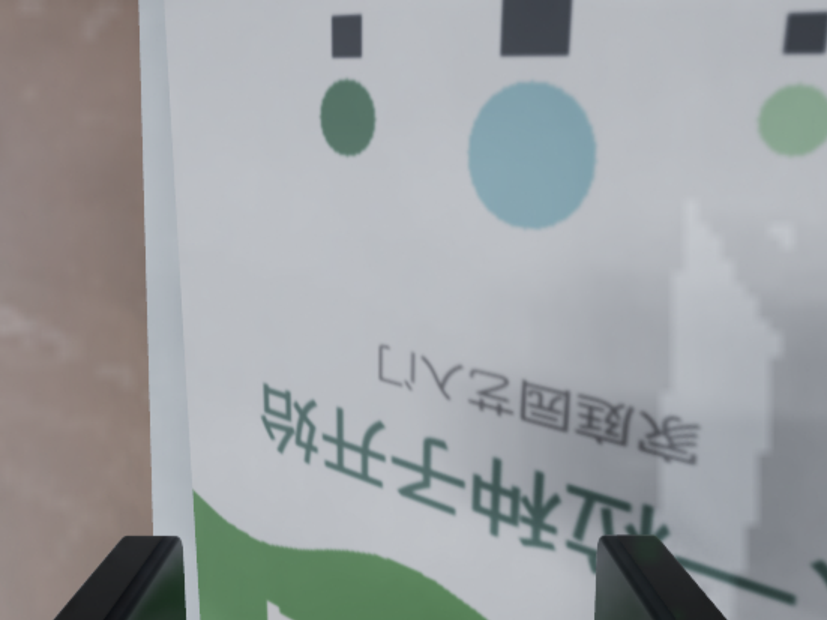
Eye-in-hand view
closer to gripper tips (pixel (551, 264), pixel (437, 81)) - Pixel (551, 264).
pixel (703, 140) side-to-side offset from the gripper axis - Right: 3.9 centimeters.
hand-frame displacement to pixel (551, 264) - Right: 2.3 centimeters, then up: 4.2 centimeters, then forward: 2.2 centimeters.
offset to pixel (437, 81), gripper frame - Right: 0.7 centimeters, then up: 7.0 centimeters, then forward: 3.3 centimeters.
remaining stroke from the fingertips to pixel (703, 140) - 0.7 centimeters.
